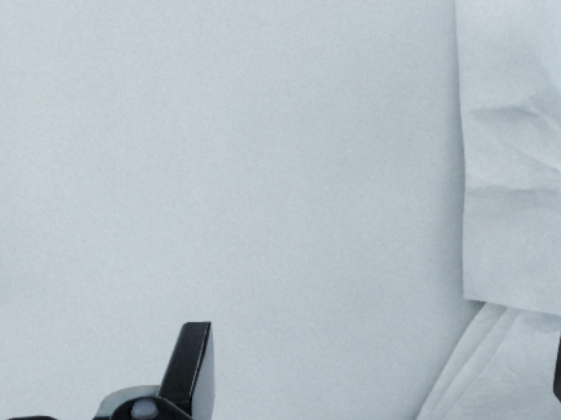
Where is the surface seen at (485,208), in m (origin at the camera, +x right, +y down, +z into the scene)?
(0.100, -0.001, 0.316)

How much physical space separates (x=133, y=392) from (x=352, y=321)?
23.3cm

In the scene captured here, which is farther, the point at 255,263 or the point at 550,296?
the point at 255,263

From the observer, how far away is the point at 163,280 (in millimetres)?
335

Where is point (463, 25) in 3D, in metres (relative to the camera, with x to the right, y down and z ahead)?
(0.085, -0.086, 0.308)

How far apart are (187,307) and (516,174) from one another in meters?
0.178

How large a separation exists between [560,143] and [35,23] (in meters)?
0.251

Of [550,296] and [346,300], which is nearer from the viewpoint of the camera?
[550,296]

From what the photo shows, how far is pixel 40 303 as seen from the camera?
33.5cm

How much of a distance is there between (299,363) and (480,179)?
137mm

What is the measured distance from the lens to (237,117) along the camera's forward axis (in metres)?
0.317

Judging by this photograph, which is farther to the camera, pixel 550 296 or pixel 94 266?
pixel 94 266

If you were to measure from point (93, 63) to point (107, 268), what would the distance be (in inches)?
4.12

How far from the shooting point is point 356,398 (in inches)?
14.02

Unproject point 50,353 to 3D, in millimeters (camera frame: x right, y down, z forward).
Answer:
(-127, 80, 342)

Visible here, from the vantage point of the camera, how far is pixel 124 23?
0.999 ft

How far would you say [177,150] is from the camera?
1.048ft

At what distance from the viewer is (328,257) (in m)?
0.336

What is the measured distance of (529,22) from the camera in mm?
290

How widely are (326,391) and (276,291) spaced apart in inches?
2.61

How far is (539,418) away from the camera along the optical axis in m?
0.350
